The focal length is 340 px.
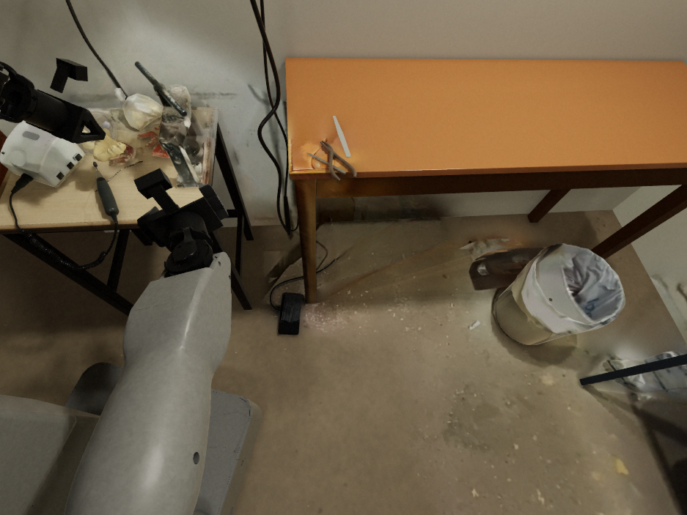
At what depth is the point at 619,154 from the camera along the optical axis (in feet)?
2.608

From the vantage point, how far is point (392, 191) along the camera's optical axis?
810 millimetres

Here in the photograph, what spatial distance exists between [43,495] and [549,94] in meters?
1.290

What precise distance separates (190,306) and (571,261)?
129.5 centimetres

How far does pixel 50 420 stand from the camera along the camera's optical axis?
453 millimetres

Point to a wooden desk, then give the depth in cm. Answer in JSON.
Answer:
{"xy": [446, 107], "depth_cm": 83.6}

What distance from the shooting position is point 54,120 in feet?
2.000

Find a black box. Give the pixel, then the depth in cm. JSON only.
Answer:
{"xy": [292, 321], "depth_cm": 130.7}

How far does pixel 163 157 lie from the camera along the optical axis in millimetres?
854

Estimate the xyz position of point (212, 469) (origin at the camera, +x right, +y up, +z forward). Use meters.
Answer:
(-0.340, -0.550, 0.873)

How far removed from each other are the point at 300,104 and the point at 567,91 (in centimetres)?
69.9

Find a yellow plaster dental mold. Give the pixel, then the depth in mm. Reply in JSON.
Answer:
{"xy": [103, 152], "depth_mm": 728}

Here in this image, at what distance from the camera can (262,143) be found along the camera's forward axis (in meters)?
0.725

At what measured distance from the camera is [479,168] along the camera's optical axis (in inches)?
29.45

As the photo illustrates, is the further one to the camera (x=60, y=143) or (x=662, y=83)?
(x=662, y=83)

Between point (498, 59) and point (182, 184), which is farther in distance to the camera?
point (498, 59)

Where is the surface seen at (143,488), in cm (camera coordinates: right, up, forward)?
(-16.1, -18.7, 27.2)

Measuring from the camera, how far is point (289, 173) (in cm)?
70.6

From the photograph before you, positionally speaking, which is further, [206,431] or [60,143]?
[60,143]

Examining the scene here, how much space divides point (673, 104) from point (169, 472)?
1.325m

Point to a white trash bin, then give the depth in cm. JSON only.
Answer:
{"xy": [580, 299], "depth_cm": 122.4}
